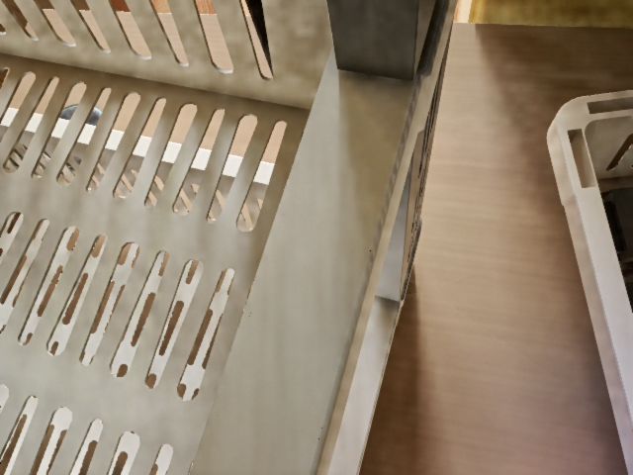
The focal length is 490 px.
The camera sees the white basket at pixel (320, 185) at a depth of eight centimetres.
distance from the spot at pixel (549, 131) to the spot at pixel (629, 169) is roughly nine centimetres
The camera's distance to the spot at pixel (189, 28) comes out to sixteen centimetres.
Between the spot at pixel (610, 280) and the spot at pixel (288, 196), the greater distance from the camera belongs to the spot at pixel (610, 280).
